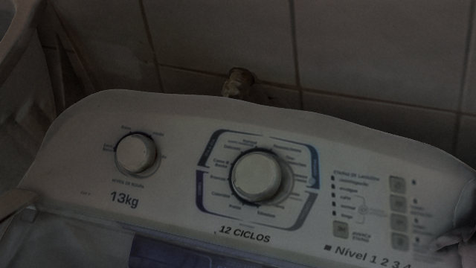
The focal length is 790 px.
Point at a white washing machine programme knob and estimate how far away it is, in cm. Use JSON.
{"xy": [253, 179], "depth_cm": 91.5}
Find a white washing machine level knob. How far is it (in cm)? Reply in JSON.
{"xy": [136, 158], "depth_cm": 96.1}
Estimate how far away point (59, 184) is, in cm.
99.5
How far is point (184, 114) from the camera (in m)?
0.975
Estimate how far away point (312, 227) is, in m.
0.903
